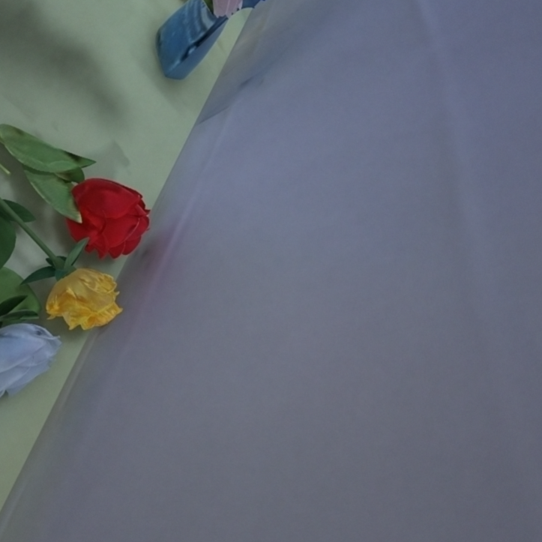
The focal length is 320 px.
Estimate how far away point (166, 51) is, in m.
0.406
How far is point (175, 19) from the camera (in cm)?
39.9
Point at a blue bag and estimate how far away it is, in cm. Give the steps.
Location: (178, 43)
Opposite edges: (165, 21), (206, 54)
Size in pixels = √((206 − 165)² + (54 − 21)²) = 53 px
Physical size ≈ 6.5 cm
Depth = focal length × physical size / size in pixels = 320 × 6.5 / 53 = 39.2 cm
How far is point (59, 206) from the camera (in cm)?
23.1
